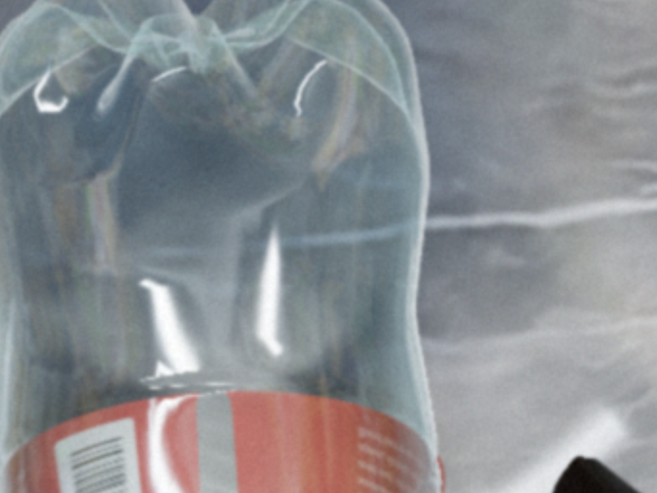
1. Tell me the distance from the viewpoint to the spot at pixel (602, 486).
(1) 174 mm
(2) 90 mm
(2)
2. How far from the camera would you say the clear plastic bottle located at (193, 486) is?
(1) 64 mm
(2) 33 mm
(1)
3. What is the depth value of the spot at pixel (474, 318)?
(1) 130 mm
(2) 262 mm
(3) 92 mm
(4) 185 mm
(1)
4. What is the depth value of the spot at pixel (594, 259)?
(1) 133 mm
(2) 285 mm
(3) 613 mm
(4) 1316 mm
(1)
